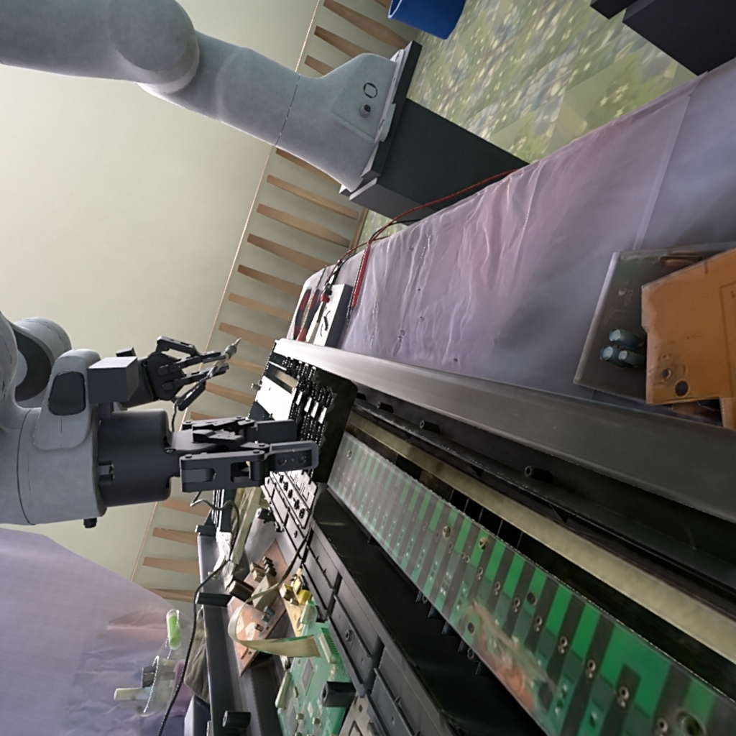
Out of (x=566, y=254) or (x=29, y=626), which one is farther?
(x=29, y=626)

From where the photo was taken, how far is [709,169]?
0.791 ft

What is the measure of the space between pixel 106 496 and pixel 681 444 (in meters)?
0.373

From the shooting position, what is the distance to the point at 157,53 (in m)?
0.638

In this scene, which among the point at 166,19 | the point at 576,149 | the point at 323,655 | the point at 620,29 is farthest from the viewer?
the point at 620,29

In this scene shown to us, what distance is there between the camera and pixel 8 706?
2.432 feet

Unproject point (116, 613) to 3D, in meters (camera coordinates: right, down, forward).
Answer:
(-0.502, 0.489, 1.028)

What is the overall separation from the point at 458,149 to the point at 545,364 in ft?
2.061

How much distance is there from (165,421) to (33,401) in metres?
0.500

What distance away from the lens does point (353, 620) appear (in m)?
0.322

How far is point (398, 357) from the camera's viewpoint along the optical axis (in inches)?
19.98

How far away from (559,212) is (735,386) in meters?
0.186

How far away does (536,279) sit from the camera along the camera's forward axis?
0.339 metres

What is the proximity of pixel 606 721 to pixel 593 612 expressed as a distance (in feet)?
0.101

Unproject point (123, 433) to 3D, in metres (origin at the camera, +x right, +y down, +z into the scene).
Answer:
(-0.183, 0.049, 0.388)

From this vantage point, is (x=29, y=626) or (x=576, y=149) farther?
(x=29, y=626)

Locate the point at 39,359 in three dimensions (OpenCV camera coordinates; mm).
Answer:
(-443, -11, 696)

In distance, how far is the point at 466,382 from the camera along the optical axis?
307mm

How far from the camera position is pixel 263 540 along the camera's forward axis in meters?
0.739

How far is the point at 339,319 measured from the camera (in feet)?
2.322

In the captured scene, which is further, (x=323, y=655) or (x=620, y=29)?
(x=620, y=29)

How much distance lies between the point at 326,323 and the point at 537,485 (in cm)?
52.2

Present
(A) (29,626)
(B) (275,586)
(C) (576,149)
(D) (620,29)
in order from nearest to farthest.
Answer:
1. (C) (576,149)
2. (B) (275,586)
3. (A) (29,626)
4. (D) (620,29)
